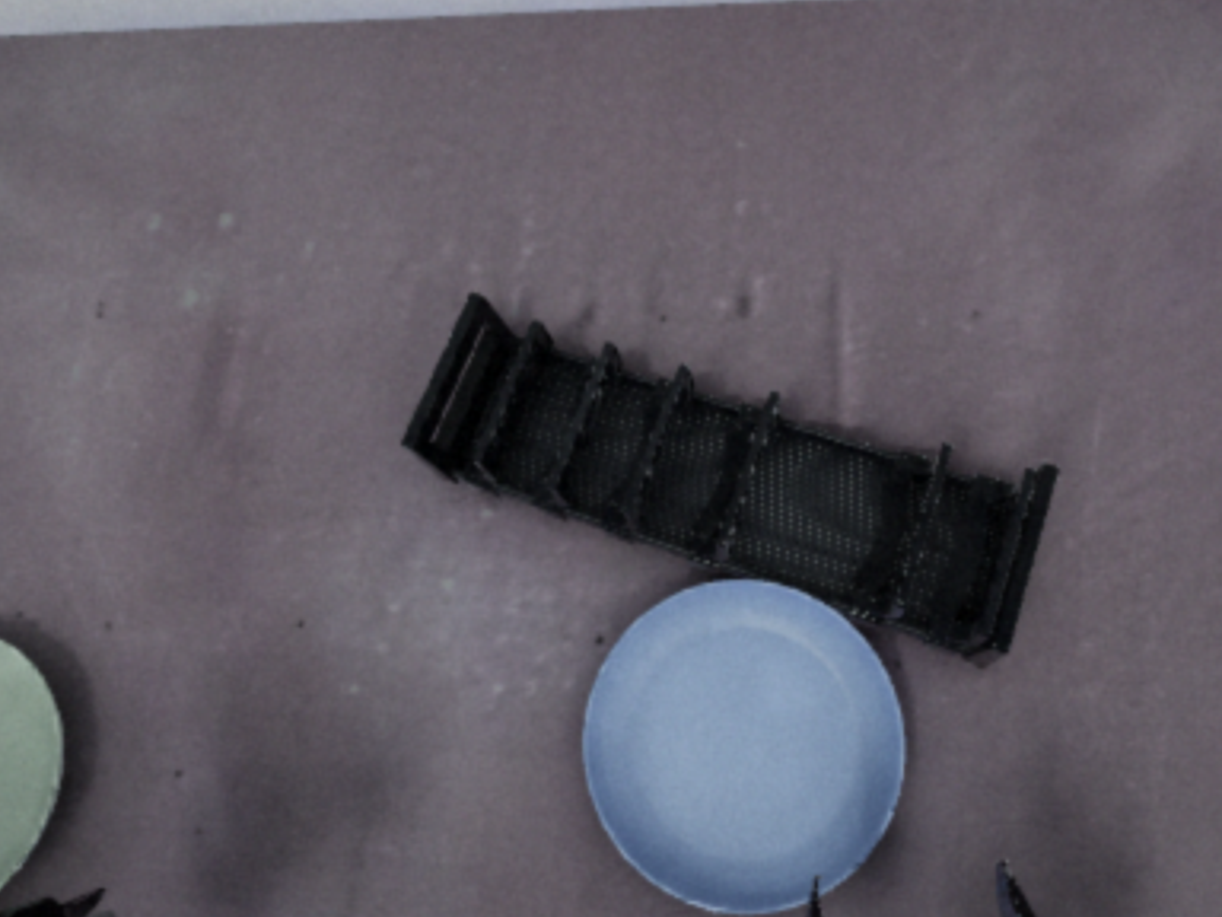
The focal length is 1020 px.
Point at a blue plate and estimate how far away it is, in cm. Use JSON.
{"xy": [800, 765], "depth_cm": 64.1}
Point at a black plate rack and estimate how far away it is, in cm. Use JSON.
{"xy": [924, 561], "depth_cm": 66.7}
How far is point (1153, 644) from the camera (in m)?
0.641
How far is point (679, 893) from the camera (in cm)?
60.4
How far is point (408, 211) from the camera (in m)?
0.815
